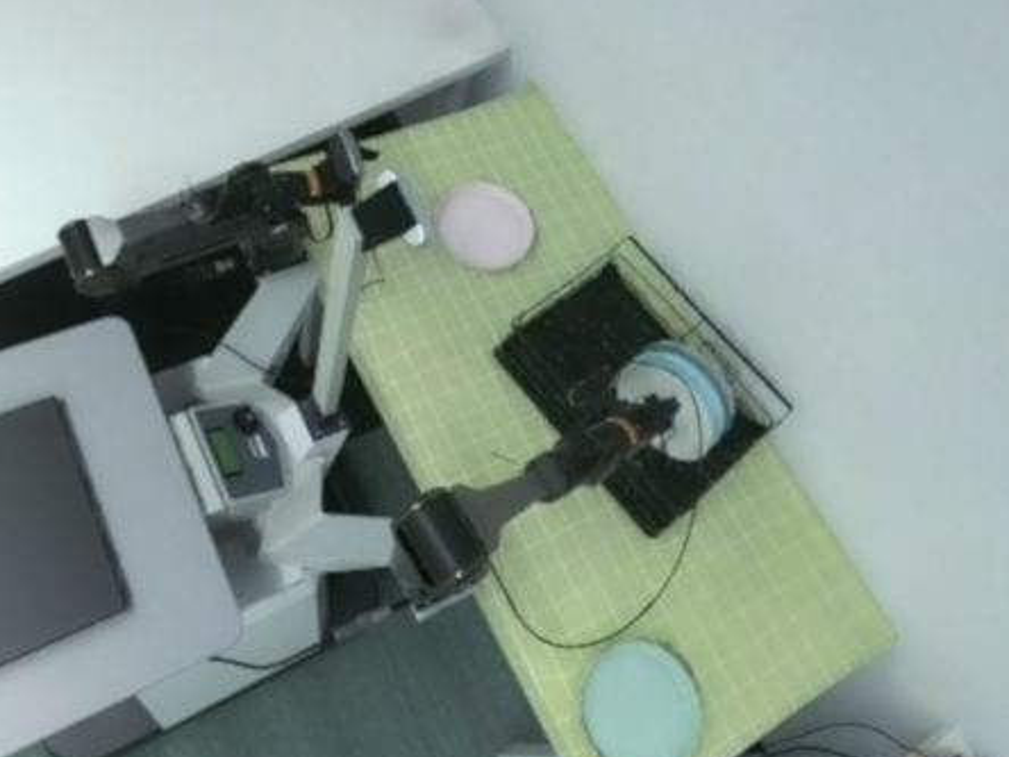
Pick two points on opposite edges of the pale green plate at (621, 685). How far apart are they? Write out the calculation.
True span ≈ 18.0 cm
Edge pixels: (580, 711), (699, 711)
Apparent span = 699 - 580 = 119 px
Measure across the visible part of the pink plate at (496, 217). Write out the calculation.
True span ≈ 18.2 cm
Edge pixels: (448, 191), (518, 260)
Apparent span = √((518 - 448)² + (260 - 191)²) = 98 px
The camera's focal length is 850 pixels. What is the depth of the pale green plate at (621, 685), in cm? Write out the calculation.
Distance from the camera = focal length · true span / apparent span = 850 · 18.0 / 119 = 128.6 cm
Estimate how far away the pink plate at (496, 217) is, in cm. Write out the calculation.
Distance from the camera = focal length · true span / apparent span = 850 · 18.2 / 98 = 157.9 cm
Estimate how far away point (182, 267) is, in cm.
221.7
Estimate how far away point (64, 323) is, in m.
2.084
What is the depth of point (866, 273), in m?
1.196
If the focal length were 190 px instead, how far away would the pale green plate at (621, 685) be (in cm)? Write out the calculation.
Distance from the camera = focal length · true span / apparent span = 190 · 18.0 / 119 = 28.7 cm
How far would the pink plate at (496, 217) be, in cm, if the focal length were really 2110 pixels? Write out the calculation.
Distance from the camera = focal length · true span / apparent span = 2110 · 18.2 / 98 = 391.9 cm
